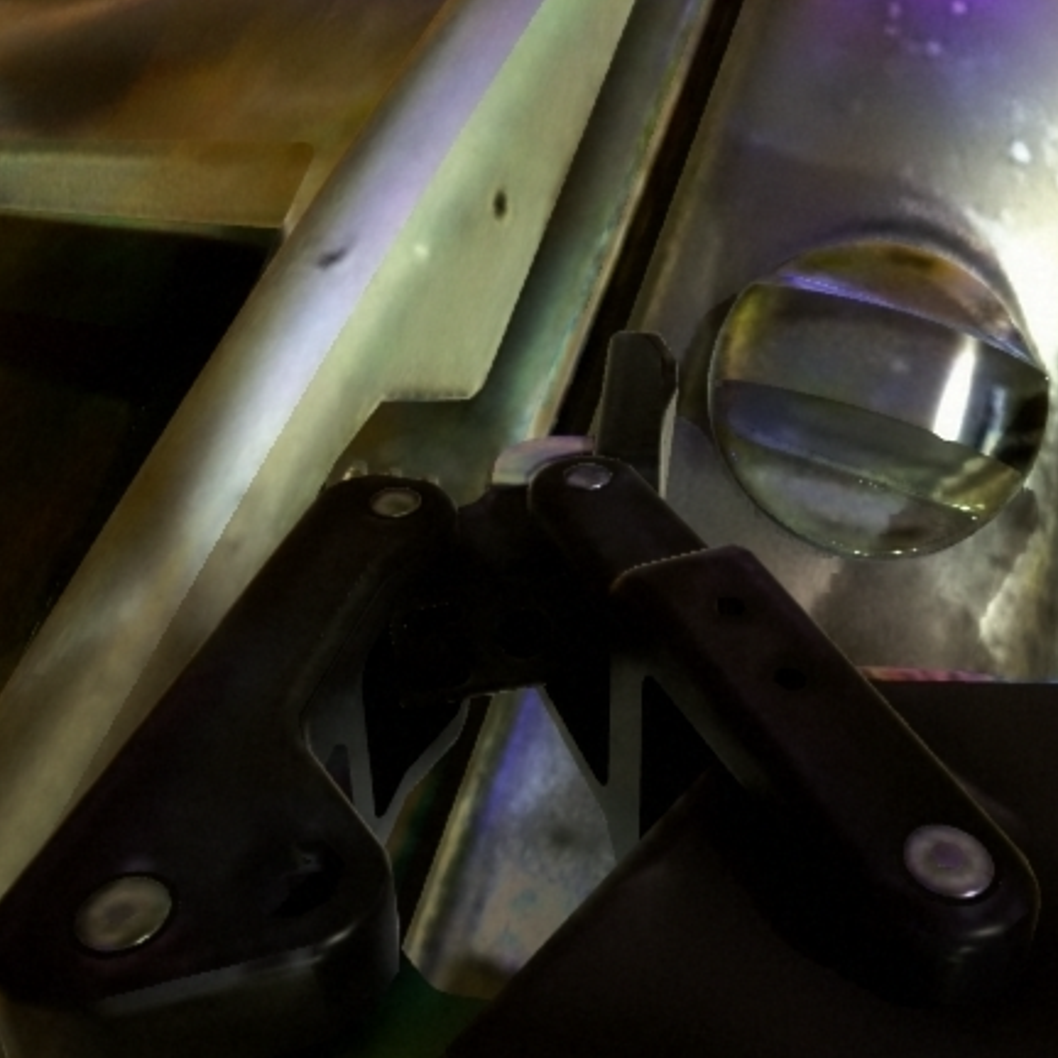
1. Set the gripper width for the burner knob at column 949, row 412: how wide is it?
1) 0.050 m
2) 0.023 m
1
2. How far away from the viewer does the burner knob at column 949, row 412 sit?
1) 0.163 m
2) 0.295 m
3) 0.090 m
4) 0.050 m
1
